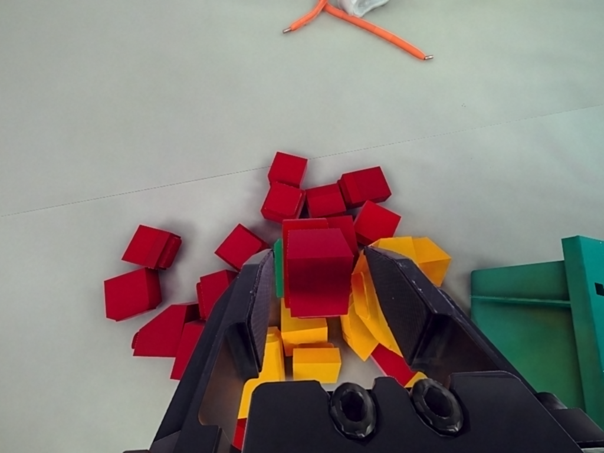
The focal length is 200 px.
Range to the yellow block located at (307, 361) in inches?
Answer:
5.1
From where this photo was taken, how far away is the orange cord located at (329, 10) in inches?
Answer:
10.9
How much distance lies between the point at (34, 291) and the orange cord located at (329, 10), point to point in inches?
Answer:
18.2
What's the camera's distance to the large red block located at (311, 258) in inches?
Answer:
3.6
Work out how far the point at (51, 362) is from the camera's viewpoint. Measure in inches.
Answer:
6.0
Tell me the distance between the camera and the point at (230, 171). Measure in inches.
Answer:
8.0
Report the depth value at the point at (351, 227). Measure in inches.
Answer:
6.0
